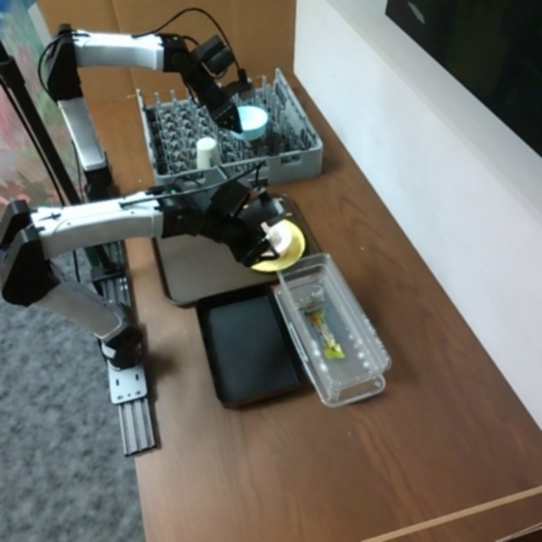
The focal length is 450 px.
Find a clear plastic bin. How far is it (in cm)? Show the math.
Location: (317, 265)
Edge pixels: (302, 257), (364, 390)
Size in pixels = √((364 - 302)² + (390 - 257)²) = 147 px
Real size ≈ 32.6 cm
Distance = focal length × real size / size in pixels = 450 × 32.6 / 147 = 99.8 cm
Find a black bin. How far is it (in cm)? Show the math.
Location: (246, 334)
Edge pixels: (206, 355), (287, 332)
Size in pixels = √((287 - 206)² + (355 - 332)²) = 84 px
Real size ≈ 18.6 cm
Distance = focal length × real size / size in pixels = 450 × 18.6 / 84 = 99.6 cm
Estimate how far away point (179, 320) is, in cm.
107.4
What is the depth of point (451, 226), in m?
1.037
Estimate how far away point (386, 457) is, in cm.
88.4
